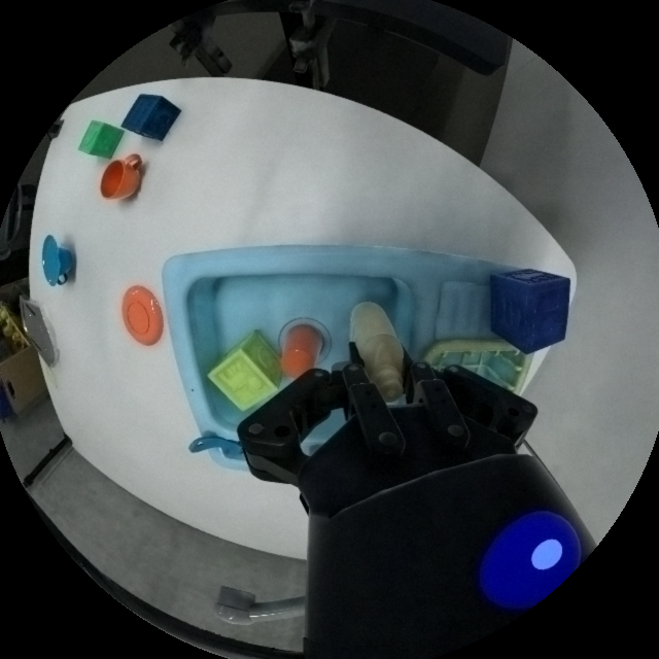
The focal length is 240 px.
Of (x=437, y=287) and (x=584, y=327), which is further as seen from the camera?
(x=584, y=327)

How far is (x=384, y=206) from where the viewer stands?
241 millimetres

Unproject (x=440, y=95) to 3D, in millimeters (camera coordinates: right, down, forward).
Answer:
(495, -1047, 603)

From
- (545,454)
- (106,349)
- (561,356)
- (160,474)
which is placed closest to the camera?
(545,454)

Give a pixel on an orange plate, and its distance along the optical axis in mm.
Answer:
[144,315], 278 mm

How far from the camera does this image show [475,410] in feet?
0.34

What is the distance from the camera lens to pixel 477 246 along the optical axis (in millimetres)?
251

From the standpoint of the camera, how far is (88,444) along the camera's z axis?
44.8 centimetres

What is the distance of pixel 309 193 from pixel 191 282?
16.1cm

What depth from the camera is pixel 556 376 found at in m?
0.27

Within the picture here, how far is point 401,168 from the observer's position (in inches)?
8.79

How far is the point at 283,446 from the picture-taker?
7.4 centimetres

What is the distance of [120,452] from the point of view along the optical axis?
427 millimetres

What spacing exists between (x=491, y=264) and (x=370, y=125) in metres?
0.21

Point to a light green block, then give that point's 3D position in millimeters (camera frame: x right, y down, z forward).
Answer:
[241, 378], at (-84, 47, 214)

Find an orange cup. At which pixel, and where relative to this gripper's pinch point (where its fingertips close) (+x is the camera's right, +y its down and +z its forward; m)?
(128, 179), offset (-0.301, -0.217, 0.019)

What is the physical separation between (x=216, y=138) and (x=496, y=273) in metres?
0.35

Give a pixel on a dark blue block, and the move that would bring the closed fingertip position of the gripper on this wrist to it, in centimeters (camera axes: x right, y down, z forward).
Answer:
(515,298), offset (10.8, -4.1, -3.0)

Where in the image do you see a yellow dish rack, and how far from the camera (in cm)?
(437, 349), 18.6 cm

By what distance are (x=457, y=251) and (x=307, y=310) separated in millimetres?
198

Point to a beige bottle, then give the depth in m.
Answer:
(388,348), 0.133 m

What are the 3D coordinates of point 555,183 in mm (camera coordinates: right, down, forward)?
(567, -366, 317)

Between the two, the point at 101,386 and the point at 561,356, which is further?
the point at 101,386
